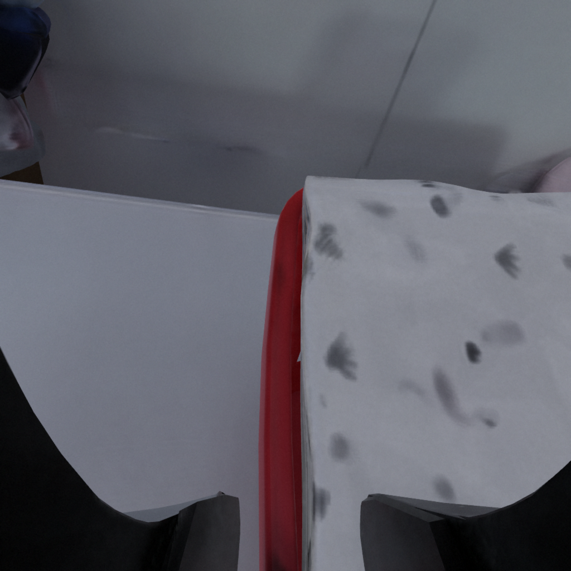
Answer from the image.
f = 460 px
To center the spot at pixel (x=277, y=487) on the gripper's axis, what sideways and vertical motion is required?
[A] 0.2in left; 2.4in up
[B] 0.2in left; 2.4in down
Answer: B
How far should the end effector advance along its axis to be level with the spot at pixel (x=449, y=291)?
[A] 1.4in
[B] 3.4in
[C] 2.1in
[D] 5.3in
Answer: D
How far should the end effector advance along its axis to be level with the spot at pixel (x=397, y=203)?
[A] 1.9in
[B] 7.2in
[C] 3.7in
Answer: B
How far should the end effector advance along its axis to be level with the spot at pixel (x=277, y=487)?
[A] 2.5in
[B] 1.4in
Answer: A
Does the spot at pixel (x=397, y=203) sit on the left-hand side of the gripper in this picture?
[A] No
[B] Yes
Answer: A
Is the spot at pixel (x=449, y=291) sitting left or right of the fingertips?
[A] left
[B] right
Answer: B
